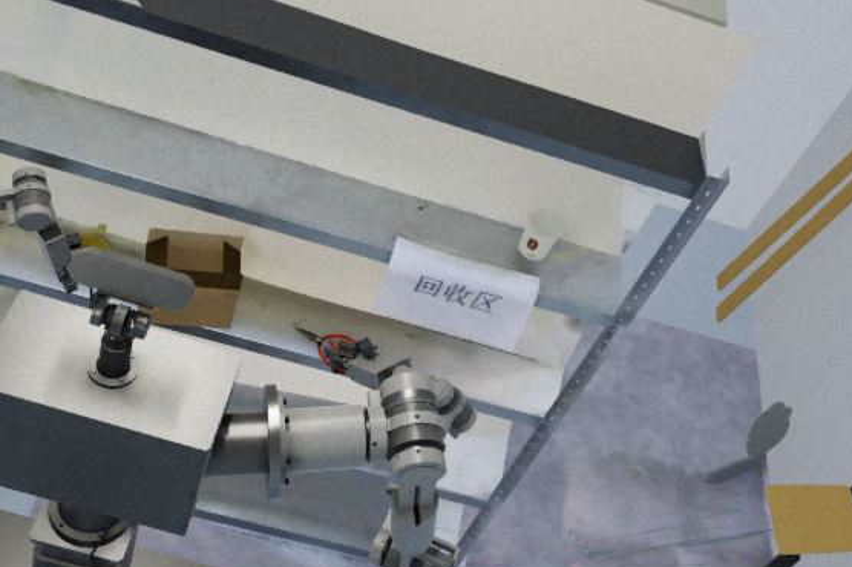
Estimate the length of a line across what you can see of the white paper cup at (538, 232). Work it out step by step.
Real size ≈ 10.2 cm
Endpoints: (522, 255), (553, 214)
Size in pixels = √((553 - 522)² + (255 - 214)²) = 51 px
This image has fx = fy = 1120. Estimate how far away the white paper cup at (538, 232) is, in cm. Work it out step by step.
Depth = focal length · real size / size in pixels = 1120 · 10.2 / 51 = 224.0 cm
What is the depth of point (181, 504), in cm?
160.0
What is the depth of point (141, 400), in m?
1.507
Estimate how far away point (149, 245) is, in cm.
227.9
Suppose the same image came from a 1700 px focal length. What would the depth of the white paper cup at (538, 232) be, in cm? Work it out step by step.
Depth = focal length · real size / size in pixels = 1700 · 10.2 / 51 = 340.0 cm
